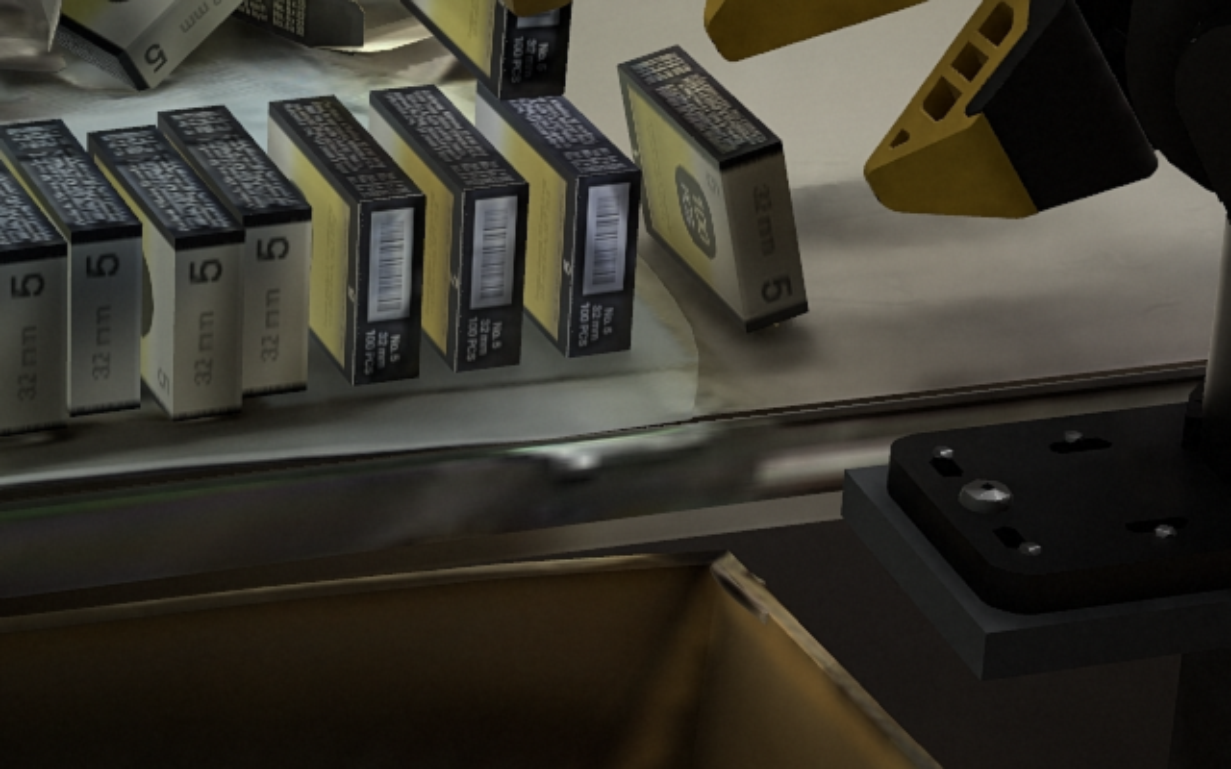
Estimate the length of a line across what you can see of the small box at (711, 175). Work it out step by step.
Real size ≈ 7.3 cm
Opposite edges: (691, 58), (738, 326)
Apparent size = √((738 - 691)² + (326 - 58)²) = 272 px
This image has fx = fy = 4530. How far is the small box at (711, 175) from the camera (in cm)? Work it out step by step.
Distance from the camera = focal length · real size / apparent size = 4530 · 7.3 / 272 = 121.6 cm
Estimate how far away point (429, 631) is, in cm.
108.3
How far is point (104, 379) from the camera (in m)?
1.08
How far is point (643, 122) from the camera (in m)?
1.17
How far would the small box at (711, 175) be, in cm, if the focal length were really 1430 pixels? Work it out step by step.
Distance from the camera = focal length · real size / apparent size = 1430 · 7.3 / 272 = 38.4 cm
